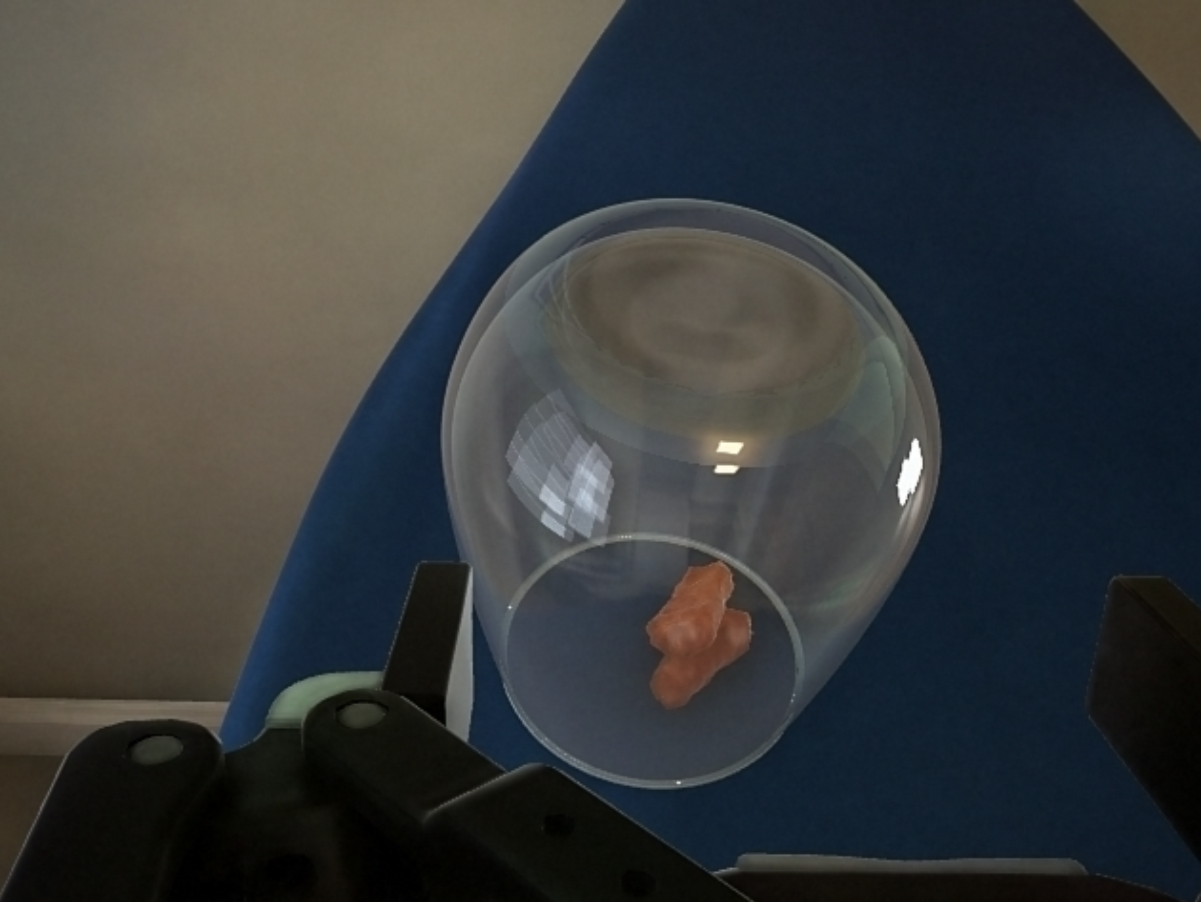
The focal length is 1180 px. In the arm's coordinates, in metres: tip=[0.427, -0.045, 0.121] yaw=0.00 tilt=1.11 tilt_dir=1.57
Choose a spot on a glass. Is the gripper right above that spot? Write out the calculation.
Glass: pixel (639, 439)
Going straight down, the gripper lands at: (711, 859)
Offset right in the image ≈ -0.019 m
Offset up in the image ≈ 0.018 m
Image right, in the arm's axes = (cos(yaw), sin(yaw)) = (cos(0.00), sin(0.00)) = (1.000, 0.000)
Image up, in the arm's axes = (-sin(yaw), cos(yaw)) = (0.000, 1.000)
Move = offset right × image right + offset up × image up = -0.019 × (1.000, 0.000) + 0.018 × (0.000, 1.000) = (-0.019, 0.018) m
Target = tip + move = (0.427, -0.045) + (-0.019, 0.018) = (0.408, -0.027) m
Distance to move = √((-0.019)² + 0.018²) = 0.026 m
Lined up (within 0.02 m)? 0.026 ≥ 0.02, so no
